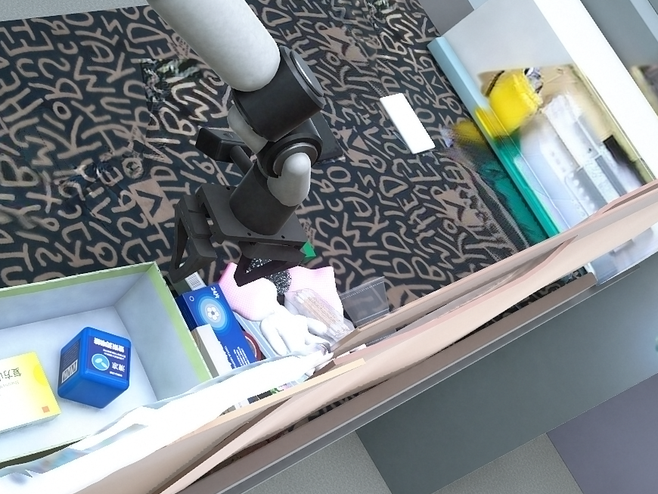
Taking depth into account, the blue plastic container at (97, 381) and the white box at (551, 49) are 1.0 metres apart.
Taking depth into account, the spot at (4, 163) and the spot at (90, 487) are 0.6 metres apart.
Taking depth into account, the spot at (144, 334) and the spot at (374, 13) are 0.8 metres apart.
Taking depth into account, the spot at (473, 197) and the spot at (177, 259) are 0.7 metres apart.
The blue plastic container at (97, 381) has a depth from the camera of 1.2 metres.
